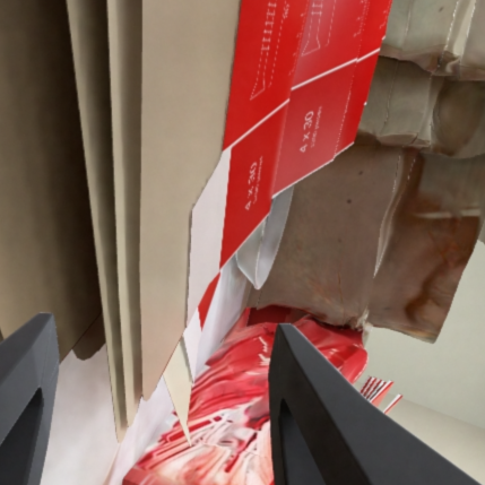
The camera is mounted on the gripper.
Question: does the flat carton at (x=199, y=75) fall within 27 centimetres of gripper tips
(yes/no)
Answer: Yes.

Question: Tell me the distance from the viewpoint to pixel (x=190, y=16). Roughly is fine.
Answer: 19 centimetres.

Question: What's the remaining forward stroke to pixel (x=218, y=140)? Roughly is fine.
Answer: 18 centimetres.

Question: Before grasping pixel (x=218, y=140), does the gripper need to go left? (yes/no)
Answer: No.

